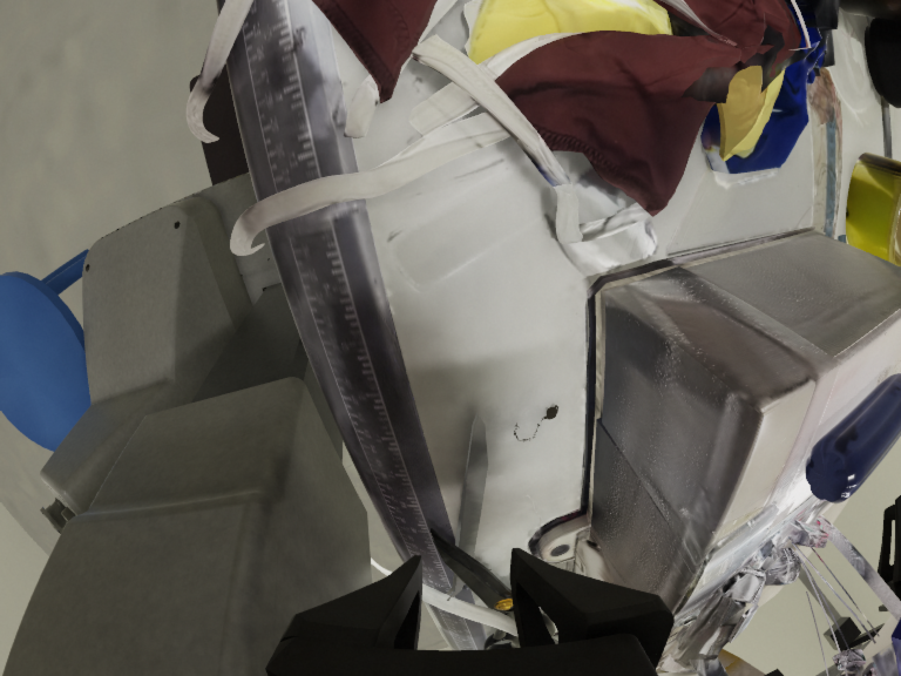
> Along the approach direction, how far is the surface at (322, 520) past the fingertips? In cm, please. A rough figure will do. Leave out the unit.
8
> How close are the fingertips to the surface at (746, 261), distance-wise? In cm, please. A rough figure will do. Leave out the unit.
18
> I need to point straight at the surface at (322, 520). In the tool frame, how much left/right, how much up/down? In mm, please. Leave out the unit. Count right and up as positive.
[-85, -30]
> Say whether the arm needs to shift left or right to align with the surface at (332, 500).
left
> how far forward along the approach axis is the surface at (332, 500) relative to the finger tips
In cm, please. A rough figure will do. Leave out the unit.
12
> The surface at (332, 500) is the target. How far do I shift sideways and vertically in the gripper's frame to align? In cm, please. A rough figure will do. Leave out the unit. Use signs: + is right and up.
[-9, -3]
